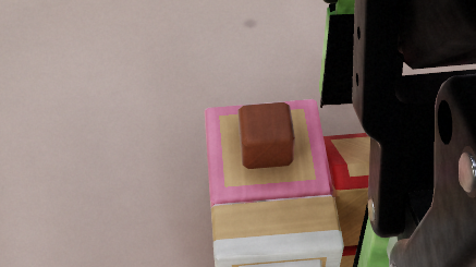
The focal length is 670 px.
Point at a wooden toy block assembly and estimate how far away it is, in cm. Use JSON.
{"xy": [261, 170], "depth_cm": 17.4}
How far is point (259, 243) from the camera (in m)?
0.162
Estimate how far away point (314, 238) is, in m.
0.162
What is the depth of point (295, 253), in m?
0.161
